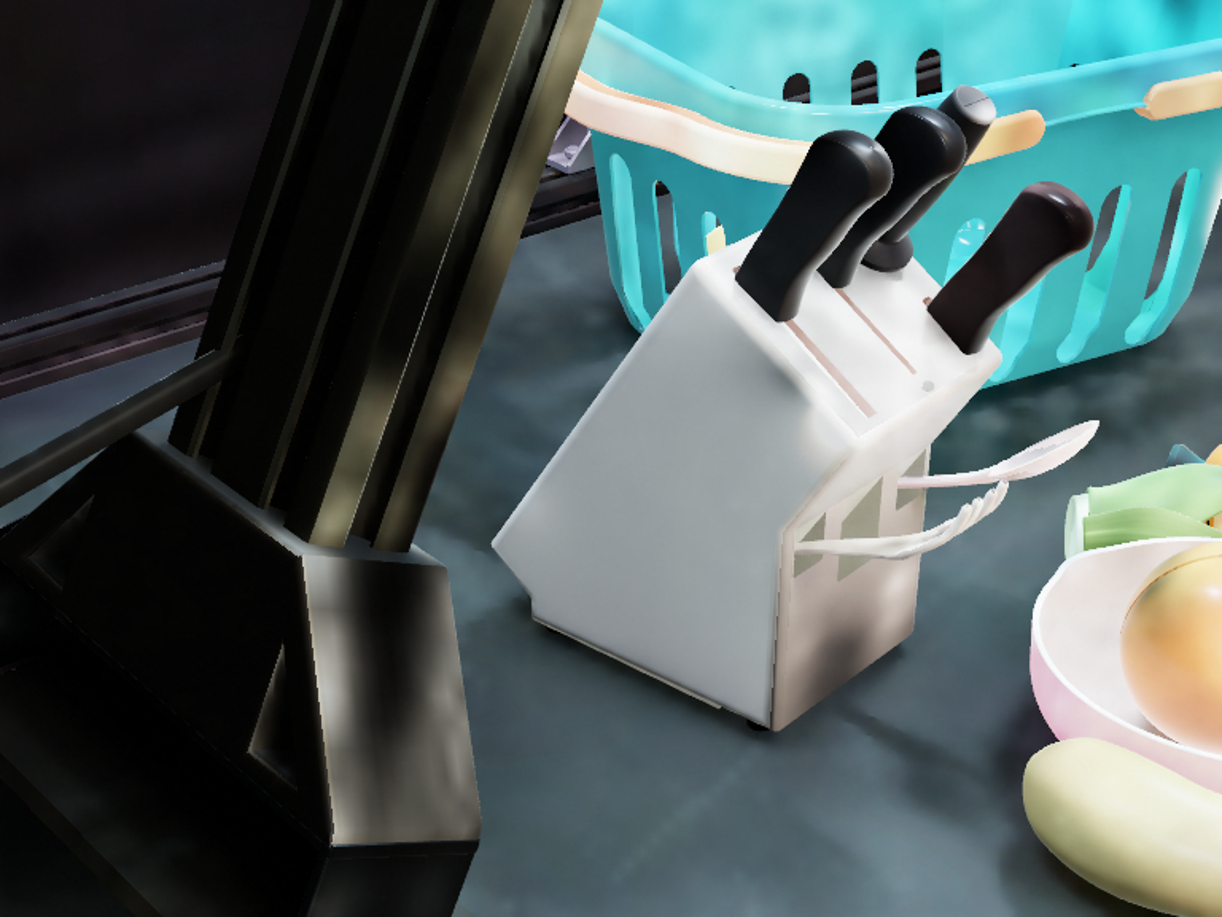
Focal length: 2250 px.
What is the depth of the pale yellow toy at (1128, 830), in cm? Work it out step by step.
Actual span ≈ 3.4 cm
Edge pixels: (1100, 888), (1160, 765)
Span in pixels = √((1160 − 1100)² + (888 − 765)²) = 137 px
Depth = focal length × actual span ÷ span in pixels = 2250 × 3.4 ÷ 137 = 55.8 cm
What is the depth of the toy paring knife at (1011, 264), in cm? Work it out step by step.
Actual span ≈ 1.8 cm
Edge pixels: (985, 238), (1033, 287)
Span in pixels = √((1033 − 985)² + (287 − 238)²) = 69 px
Depth = focal length × actual span ÷ span in pixels = 2250 × 1.8 ÷ 69 = 58.7 cm
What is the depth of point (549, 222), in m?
0.940
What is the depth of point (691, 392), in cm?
59.1
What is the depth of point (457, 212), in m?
0.318
